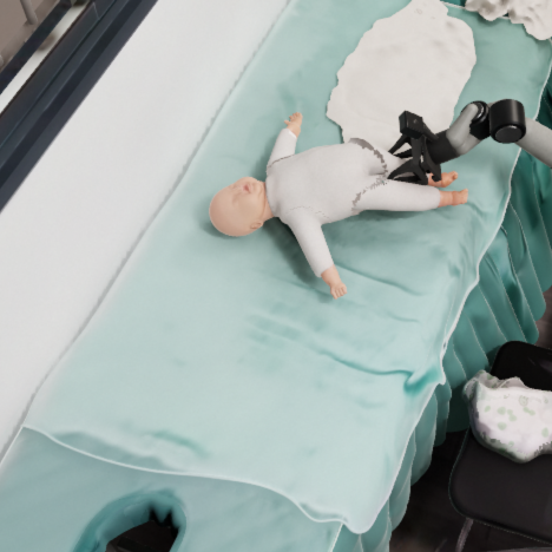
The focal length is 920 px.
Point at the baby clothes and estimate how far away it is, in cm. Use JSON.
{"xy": [534, 426], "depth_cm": 177.6}
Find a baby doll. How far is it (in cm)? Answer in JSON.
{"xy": [328, 196], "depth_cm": 167.7}
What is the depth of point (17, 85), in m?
1.379
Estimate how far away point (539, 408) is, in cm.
179.7
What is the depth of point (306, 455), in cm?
154.3
